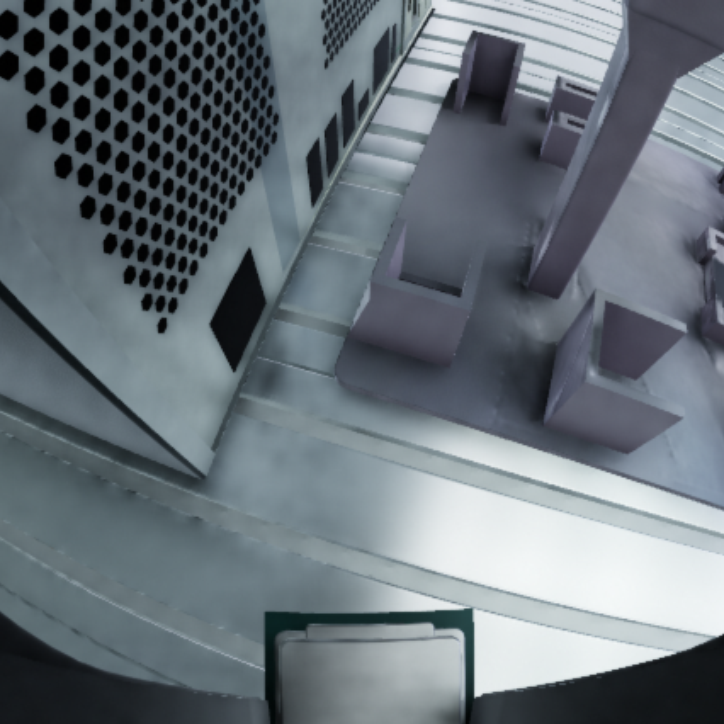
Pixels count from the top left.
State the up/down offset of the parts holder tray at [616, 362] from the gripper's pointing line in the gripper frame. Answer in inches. 2.3 inches up
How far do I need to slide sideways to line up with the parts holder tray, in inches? 3.8 inches right
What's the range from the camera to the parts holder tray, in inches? approx. 6.7 inches
